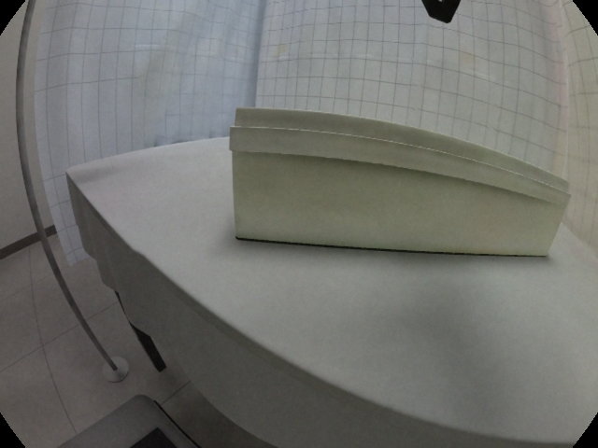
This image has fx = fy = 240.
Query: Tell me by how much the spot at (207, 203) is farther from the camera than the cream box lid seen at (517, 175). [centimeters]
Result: 9 cm
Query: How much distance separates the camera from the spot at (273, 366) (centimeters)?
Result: 10 cm
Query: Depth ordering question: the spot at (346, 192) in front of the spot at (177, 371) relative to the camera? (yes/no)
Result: Yes
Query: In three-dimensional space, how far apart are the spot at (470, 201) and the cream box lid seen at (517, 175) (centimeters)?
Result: 5 cm
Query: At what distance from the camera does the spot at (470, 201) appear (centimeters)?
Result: 16 cm
